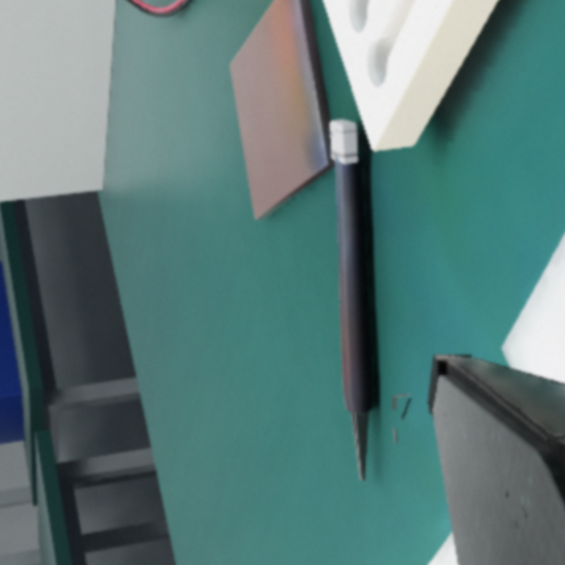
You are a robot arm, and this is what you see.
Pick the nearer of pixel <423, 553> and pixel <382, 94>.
pixel <382, 94>

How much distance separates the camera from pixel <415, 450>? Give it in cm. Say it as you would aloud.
thirty-one centimetres

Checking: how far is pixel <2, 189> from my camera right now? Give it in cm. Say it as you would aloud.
eighty-one centimetres

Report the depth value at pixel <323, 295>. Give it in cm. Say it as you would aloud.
thirty-seven centimetres

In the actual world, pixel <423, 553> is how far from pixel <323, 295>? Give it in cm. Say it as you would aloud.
nine centimetres

